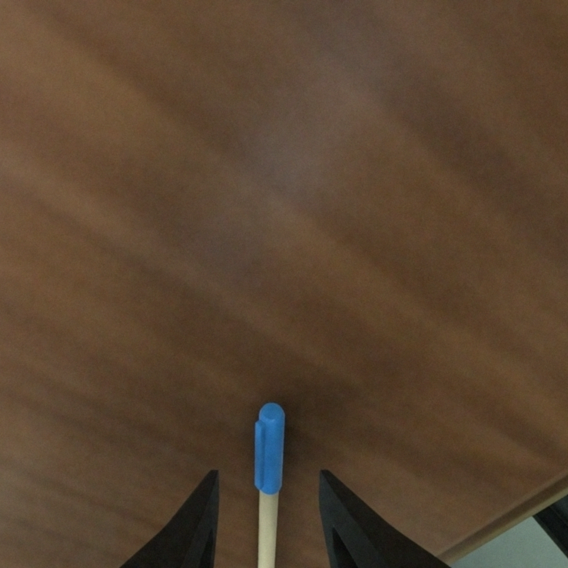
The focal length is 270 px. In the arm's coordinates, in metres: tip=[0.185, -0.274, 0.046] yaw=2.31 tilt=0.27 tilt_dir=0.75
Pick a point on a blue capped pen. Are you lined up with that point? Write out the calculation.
Blue capped pen: at (267, 480)
Going straight down, the gripper lands at: (267, 468)
Error right in the image ≈ 0.000 m
Error up in the image ≈ -0.006 m
Image right, in the arm's axes = (cos(yaw), sin(yaw)) = (cos(2.31), sin(2.31)) = (-0.674, 0.739)
Image up, in the arm's axes = (-sin(yaw), cos(yaw)) = (-0.739, -0.674)
Move = error right · image right + error up · image up = 0.000 · (-0.674, 0.739) + (-0.006) · (-0.739, -0.674) = (0.004, 0.004) m
Goal = tip + move = (0.185, -0.274) + (0.004, 0.004) = (0.189, -0.270) m
Distance to move = √(0.004² + 0.004²) = 0.006 m
Lined up (within 0.02 m)? 0.006 < 0.02, so yes
